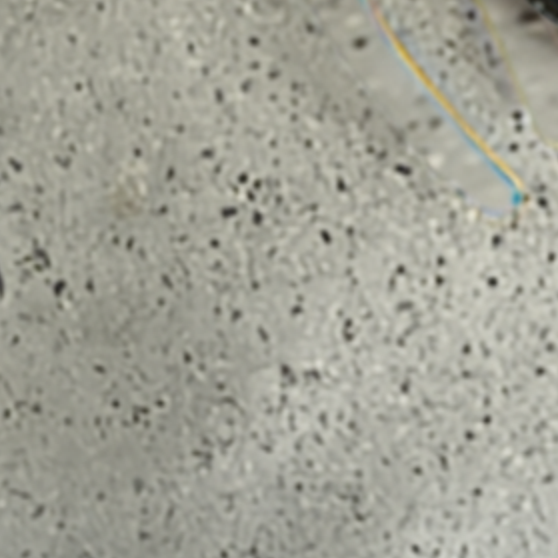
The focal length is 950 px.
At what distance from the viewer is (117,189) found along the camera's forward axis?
28.4cm

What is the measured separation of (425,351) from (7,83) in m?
0.14

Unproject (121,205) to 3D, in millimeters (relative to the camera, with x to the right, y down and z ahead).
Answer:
(-46, -22, 284)

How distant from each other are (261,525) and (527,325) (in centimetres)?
9.8

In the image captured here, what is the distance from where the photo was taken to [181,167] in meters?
0.28

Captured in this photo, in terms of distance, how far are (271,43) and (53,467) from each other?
141 millimetres

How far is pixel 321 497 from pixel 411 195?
0.09 meters

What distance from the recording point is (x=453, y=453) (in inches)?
10.95

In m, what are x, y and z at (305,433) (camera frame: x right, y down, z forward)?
(0.008, 0.046, 0.282)

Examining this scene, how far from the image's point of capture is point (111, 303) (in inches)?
11.23

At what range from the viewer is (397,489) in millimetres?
280

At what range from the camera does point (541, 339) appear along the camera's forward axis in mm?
274

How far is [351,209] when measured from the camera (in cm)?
27.8

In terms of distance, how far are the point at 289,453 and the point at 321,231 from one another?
66 millimetres

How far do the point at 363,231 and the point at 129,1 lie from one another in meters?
0.10

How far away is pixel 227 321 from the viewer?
0.927ft

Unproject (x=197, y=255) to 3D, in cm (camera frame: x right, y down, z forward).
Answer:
(-2.4, -0.7, 28.2)

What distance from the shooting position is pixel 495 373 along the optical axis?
276 mm
